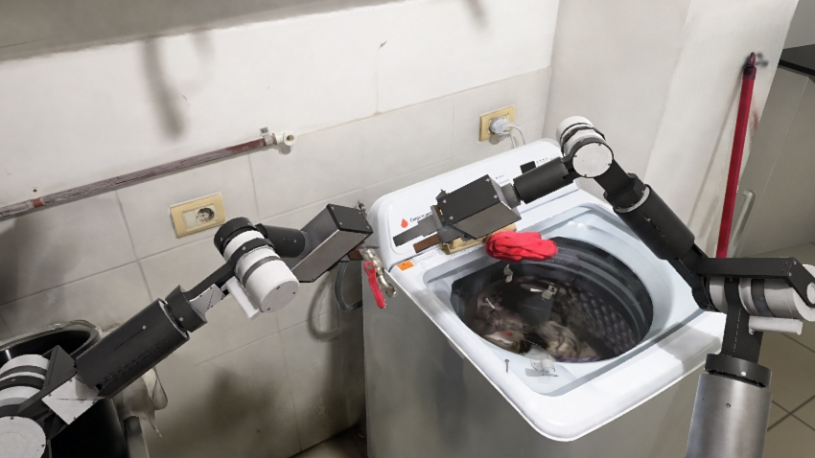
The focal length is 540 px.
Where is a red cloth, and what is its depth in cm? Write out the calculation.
Pixel: (512, 240)
Edges: (485, 246), (557, 246)
Span in the image = 557 - 485 = 72 px
Actual span ≈ 16.4 cm
Distance from the camera = focal length · actual span / span in the image = 540 · 16.4 / 72 = 123.0 cm
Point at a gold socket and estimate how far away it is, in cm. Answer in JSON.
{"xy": [483, 121], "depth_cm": 154.1}
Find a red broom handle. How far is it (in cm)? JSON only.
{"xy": [738, 145], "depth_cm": 143.3}
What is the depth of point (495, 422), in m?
1.002
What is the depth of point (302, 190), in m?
1.379
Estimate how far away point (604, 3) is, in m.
1.356
